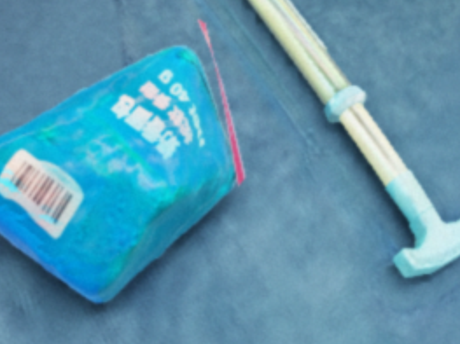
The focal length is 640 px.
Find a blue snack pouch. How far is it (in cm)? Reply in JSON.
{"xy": [100, 222], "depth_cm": 28.9}
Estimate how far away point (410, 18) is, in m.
0.46
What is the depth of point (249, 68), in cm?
42.3
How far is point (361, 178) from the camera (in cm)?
38.0
